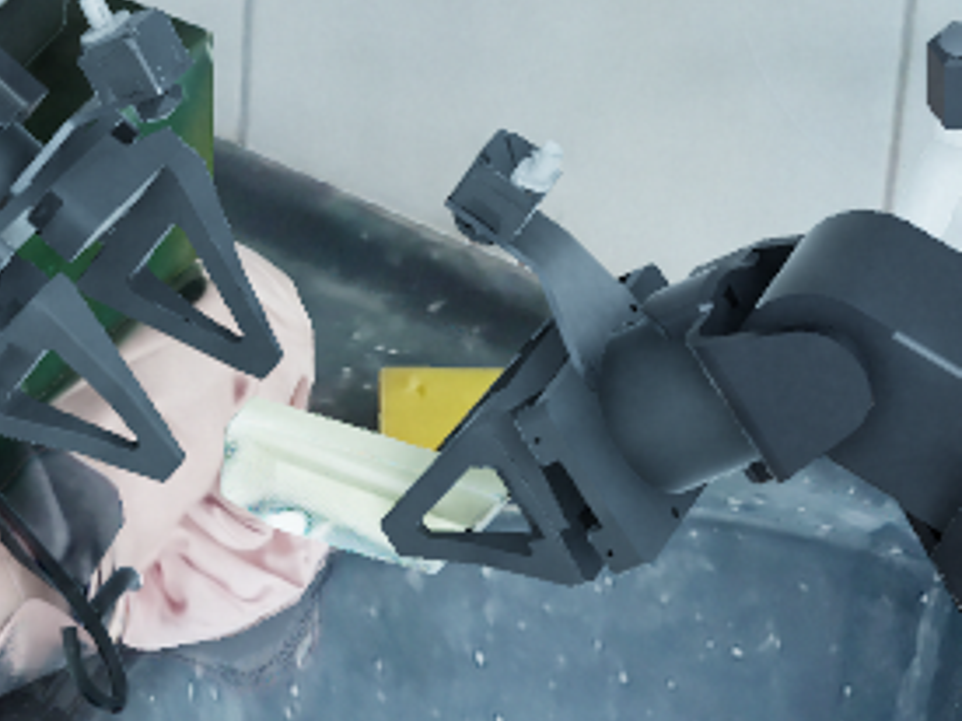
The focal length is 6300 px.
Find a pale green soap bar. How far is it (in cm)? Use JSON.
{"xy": [316, 491], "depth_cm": 212.3}
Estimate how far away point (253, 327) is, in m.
2.181
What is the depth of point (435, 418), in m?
2.612
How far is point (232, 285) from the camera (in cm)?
217.8
